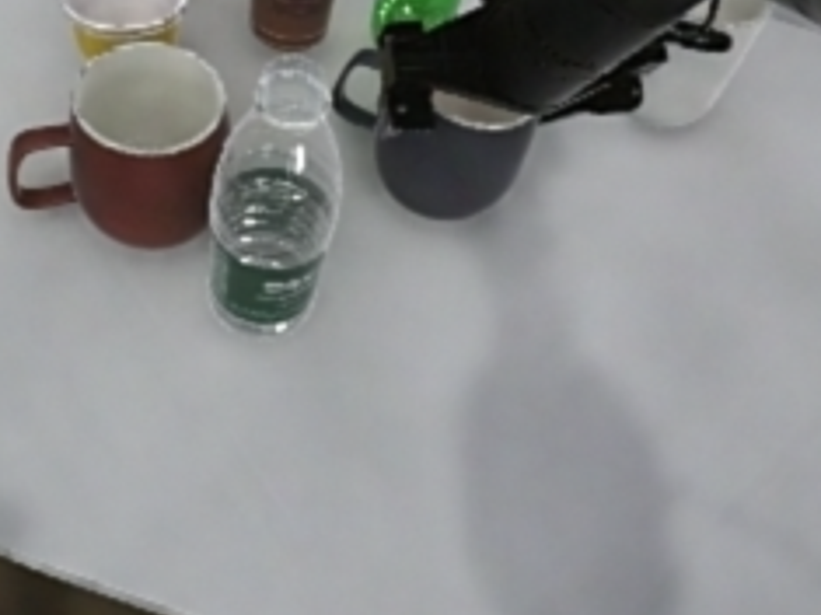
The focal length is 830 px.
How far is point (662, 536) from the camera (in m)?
0.428
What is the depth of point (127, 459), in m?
0.418
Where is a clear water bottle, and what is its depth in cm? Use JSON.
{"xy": [267, 179], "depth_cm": 34.8}
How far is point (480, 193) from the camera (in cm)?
48.4
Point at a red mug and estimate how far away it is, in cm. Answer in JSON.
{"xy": [141, 155], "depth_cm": 40.9}
